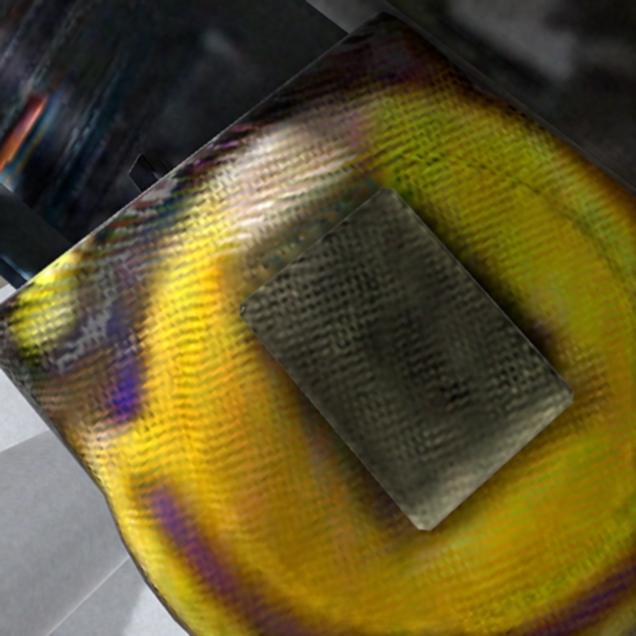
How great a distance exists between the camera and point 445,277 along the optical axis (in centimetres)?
6.2

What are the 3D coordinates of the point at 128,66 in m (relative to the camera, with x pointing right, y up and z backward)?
(-0.035, 0.047, -0.120)

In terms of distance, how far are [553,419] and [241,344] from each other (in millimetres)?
31

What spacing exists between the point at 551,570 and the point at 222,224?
0.048 metres

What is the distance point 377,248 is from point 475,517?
0.028 m

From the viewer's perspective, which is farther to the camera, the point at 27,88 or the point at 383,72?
the point at 27,88

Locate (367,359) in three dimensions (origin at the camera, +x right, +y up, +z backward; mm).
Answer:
(5, -4, -61)

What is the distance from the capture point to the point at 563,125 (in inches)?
2.63

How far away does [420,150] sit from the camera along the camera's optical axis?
0.069 metres

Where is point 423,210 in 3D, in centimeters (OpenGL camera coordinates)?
(1.1, 1.1, -6.7)

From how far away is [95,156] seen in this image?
12.3cm

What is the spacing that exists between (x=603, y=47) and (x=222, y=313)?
47 mm

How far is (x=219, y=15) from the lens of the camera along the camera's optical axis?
0.115 m

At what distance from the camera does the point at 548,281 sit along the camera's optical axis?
6.6 cm

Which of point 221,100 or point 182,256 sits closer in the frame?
point 182,256

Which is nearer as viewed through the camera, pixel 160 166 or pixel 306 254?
pixel 306 254

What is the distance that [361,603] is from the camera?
61mm

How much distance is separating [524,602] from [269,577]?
25mm

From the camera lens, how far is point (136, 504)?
6.3 centimetres

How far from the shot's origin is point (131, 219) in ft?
0.224

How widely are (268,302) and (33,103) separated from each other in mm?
91
